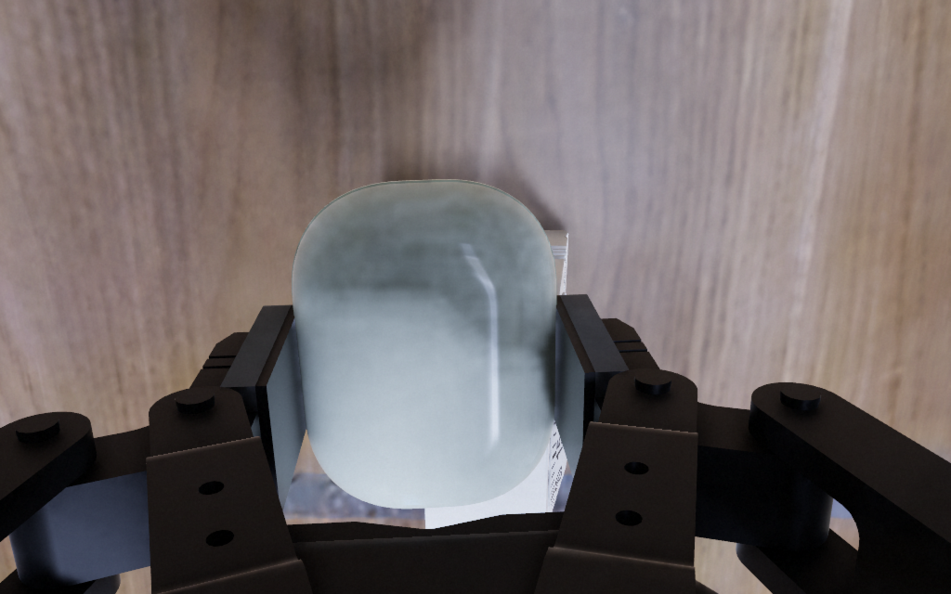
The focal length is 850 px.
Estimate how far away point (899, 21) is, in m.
0.26
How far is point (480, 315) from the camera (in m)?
0.14
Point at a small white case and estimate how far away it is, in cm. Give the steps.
Position in the image: (396, 314)
Edges: (420, 180), (432, 507)
Size in pixels = √((432 − 420)² + (507 − 180)²) = 327 px
Real size ≈ 5.8 cm
Depth = focal length × real size ÷ size in pixels = 850 × 5.8 ÷ 327 = 15.1 cm
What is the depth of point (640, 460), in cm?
8.9
